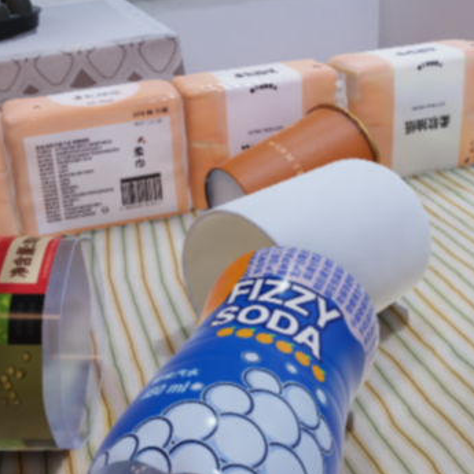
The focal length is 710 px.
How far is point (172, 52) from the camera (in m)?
1.15
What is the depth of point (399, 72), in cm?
47.8
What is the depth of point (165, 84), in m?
0.47
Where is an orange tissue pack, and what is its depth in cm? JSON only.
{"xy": [52, 162], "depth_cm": 44.8}
